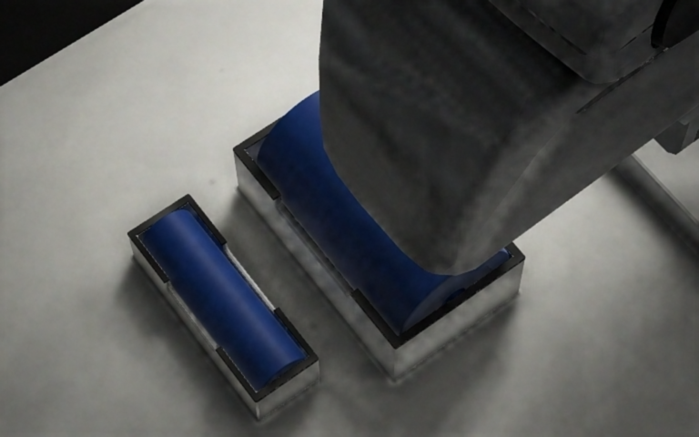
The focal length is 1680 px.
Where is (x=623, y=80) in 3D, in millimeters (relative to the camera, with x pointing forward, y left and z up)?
(292, -48, 24)

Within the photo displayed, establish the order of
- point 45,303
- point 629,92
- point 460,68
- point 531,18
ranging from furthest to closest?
point 45,303 → point 629,92 → point 460,68 → point 531,18

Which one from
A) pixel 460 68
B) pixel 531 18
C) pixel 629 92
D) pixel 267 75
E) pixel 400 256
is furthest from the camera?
pixel 267 75

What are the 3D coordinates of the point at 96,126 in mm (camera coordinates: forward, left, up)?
(435, 66, 24)

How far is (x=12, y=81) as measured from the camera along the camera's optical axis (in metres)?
0.442

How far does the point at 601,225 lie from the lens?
421mm

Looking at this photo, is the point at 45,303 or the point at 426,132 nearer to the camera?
the point at 426,132

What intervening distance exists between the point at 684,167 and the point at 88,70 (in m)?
0.157

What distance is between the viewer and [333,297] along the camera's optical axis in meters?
0.406

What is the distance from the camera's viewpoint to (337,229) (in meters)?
0.391

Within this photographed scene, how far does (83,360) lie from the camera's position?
1.332 feet

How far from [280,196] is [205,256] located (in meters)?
0.023

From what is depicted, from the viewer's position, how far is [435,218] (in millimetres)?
290

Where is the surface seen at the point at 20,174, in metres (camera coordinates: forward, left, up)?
(0.429, 0.084, 0.011)

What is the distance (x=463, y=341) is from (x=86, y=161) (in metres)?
0.108

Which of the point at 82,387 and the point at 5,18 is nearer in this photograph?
the point at 82,387

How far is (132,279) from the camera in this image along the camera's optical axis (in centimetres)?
41.5

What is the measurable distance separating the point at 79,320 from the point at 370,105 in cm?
14.8

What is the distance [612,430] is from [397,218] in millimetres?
118

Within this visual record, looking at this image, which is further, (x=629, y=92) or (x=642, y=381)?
(x=642, y=381)

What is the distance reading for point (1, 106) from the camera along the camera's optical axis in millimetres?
438

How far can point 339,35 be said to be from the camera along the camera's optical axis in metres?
0.285

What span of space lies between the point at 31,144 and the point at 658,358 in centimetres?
16.8
